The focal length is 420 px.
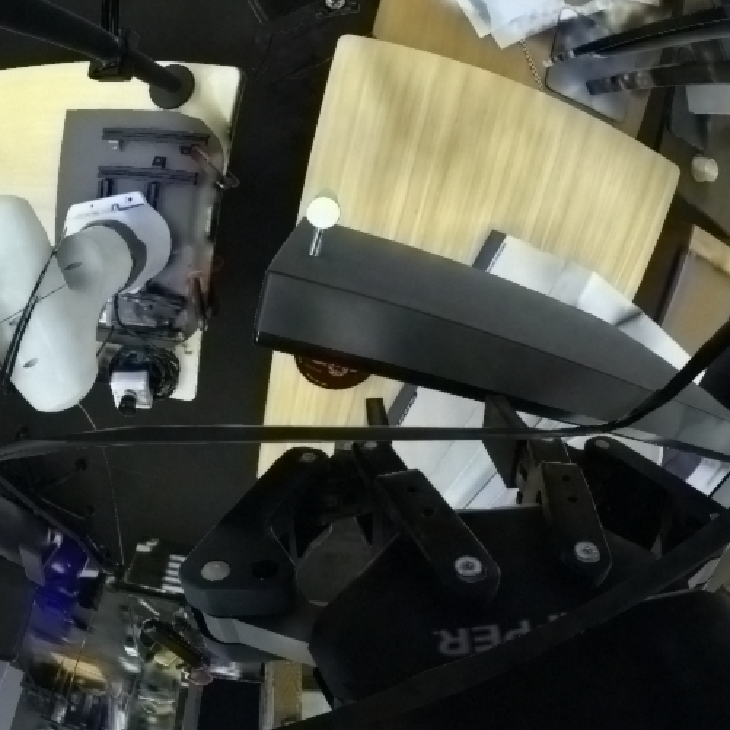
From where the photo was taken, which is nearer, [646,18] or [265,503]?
[265,503]

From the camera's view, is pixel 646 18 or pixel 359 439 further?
pixel 646 18

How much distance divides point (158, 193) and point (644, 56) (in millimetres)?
1035

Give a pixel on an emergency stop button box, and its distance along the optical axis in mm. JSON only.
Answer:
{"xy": [136, 382], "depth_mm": 704}

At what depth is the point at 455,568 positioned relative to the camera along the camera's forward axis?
68 mm

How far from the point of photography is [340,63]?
1.779 ft

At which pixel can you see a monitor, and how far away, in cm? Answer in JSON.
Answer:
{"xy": [609, 63], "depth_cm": 58.3}

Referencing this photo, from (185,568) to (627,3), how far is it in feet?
3.633

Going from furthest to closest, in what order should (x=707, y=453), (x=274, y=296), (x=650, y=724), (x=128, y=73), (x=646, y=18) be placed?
1. (x=646, y=18)
2. (x=128, y=73)
3. (x=707, y=453)
4. (x=274, y=296)
5. (x=650, y=724)

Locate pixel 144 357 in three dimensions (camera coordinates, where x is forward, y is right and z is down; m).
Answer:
(0.749, -0.438, -0.018)

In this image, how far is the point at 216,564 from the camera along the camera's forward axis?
7.2 centimetres

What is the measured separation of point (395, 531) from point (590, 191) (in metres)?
0.809

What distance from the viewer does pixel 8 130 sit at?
515 mm

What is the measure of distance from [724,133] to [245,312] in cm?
166.8

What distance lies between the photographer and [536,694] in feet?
0.098

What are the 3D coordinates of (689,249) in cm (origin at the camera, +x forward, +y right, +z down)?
(82.0, 84.3, -30.6)

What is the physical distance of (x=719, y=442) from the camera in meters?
0.215

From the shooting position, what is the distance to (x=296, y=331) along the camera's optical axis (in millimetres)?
159

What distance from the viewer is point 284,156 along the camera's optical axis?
4.247 ft
